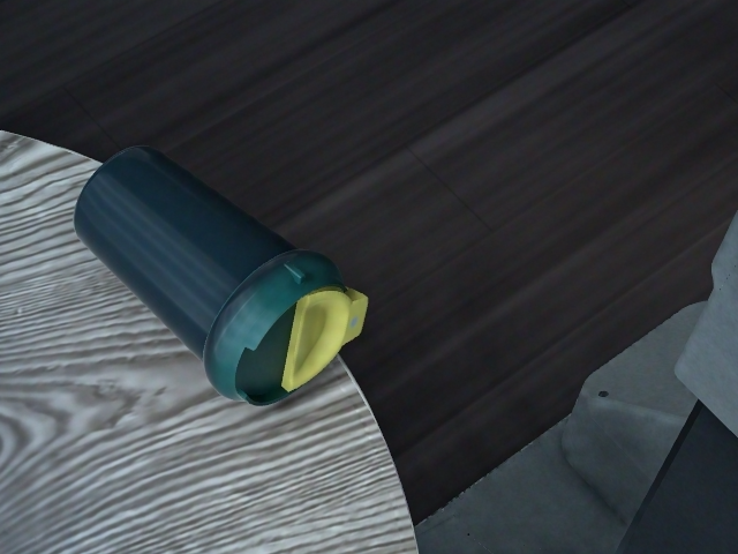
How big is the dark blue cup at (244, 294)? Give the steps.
Actual size ≈ 15.3 cm
Opposite edges: (111, 157), (319, 372)
Size in the image = √((319 − 111)² + (372 − 157)²) = 299 px
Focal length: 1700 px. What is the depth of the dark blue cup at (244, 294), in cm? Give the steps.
Depth = focal length × actual size ÷ size in the image = 1700 × 15.3 ÷ 299 = 87.0 cm
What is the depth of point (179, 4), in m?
2.454
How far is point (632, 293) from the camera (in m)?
2.256
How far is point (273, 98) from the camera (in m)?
2.375
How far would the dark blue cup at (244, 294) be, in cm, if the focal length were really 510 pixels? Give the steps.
Depth = focal length × actual size ÷ size in the image = 510 × 15.3 ÷ 299 = 26.1 cm
